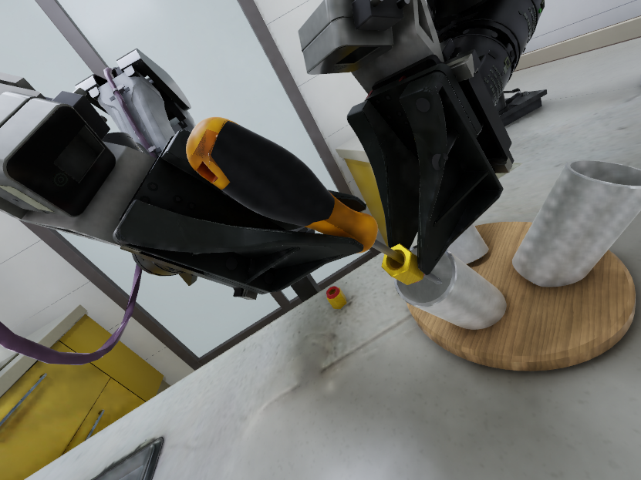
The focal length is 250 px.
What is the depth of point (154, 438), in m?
0.33
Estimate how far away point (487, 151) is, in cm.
18.0
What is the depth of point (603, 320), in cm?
18.8
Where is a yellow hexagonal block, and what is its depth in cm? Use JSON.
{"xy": [409, 276], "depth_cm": 17.5}
